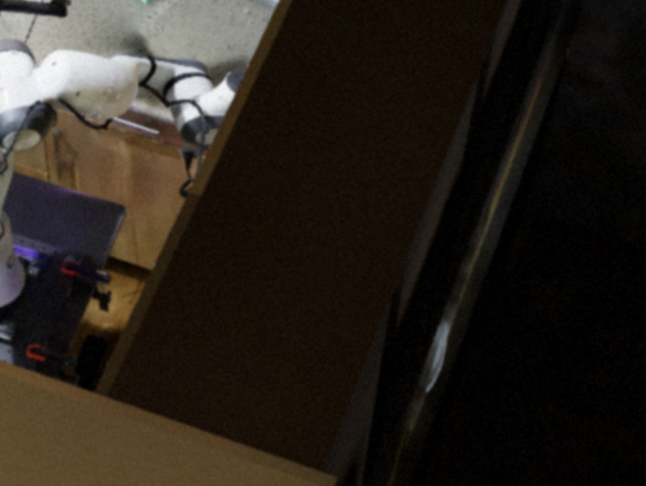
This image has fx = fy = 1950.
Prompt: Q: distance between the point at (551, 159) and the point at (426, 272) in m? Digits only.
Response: 2.11

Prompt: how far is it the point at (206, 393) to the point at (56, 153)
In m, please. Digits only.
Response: 2.25

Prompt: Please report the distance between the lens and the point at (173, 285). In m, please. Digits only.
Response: 2.50

